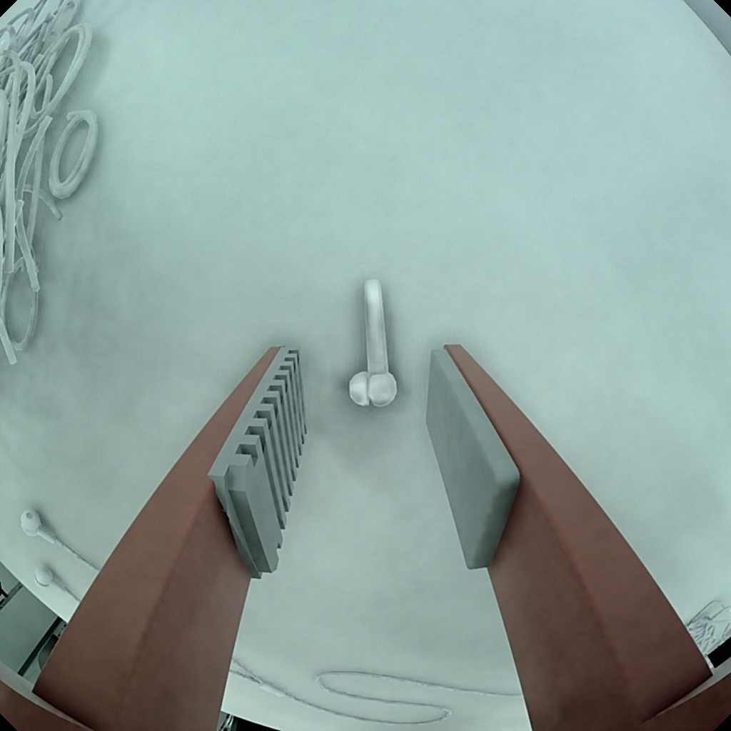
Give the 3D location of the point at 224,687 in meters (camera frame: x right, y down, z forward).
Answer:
(-0.016, 0.036, 0.024)

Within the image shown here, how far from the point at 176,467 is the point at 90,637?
22 millimetres

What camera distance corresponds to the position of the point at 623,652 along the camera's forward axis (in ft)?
0.044

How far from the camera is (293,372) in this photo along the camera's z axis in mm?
63

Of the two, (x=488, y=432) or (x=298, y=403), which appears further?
(x=298, y=403)

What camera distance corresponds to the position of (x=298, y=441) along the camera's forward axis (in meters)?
0.067

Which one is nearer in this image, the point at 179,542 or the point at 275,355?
the point at 179,542

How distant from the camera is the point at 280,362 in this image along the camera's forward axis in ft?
0.205

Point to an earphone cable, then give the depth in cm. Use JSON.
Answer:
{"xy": [352, 673], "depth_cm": 11.8}

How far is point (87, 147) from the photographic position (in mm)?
66

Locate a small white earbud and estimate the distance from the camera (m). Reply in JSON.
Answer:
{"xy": [376, 383], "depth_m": 0.077}

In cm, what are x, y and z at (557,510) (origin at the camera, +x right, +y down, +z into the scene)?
(1.9, 1.4, 2.8)

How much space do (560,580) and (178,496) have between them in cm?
3.7

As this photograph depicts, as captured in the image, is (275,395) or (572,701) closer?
(572,701)

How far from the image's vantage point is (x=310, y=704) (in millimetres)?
131

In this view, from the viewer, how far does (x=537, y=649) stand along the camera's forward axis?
0.077ft

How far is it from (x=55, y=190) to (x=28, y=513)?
139mm

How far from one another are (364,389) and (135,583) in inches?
2.44

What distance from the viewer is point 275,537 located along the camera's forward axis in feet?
0.146
